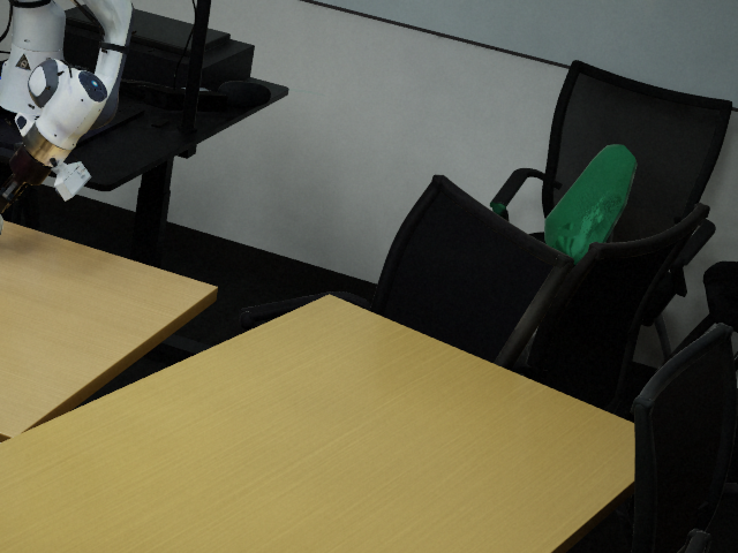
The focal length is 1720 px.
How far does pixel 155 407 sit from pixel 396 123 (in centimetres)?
235.6

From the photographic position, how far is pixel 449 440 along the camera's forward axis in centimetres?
294.4

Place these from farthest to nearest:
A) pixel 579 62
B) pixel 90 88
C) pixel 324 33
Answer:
pixel 324 33
pixel 579 62
pixel 90 88

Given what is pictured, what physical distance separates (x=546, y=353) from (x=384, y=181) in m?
1.699

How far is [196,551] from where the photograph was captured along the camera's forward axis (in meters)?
2.469

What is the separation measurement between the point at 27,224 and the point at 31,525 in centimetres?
135.6

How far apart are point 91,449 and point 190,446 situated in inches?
6.44

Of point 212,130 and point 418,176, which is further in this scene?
point 418,176

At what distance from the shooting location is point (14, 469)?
101.57 inches

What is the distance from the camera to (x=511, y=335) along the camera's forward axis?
3.305 meters

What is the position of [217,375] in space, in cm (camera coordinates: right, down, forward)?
(-26.5, 17.2, 300.4)

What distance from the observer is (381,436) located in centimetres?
291.1

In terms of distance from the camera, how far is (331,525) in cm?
260.7

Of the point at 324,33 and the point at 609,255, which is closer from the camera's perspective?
the point at 609,255

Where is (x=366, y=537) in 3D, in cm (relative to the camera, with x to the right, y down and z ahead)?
(-0.4, 39.4, 259.5)

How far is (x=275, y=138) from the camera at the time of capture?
5215 millimetres

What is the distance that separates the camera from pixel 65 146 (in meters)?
3.234
